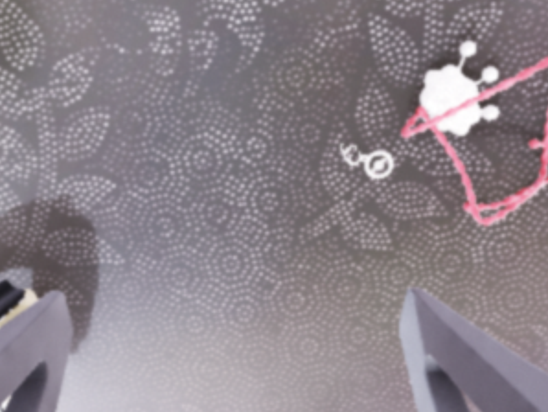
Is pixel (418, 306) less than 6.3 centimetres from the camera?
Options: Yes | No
No

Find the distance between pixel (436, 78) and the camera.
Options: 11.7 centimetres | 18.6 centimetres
18.6 centimetres

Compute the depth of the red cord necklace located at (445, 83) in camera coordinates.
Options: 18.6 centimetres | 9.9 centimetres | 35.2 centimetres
18.6 centimetres

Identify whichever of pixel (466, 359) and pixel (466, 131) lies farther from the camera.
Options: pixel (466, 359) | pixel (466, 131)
pixel (466, 131)

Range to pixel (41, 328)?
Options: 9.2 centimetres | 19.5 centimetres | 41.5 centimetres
9.2 centimetres

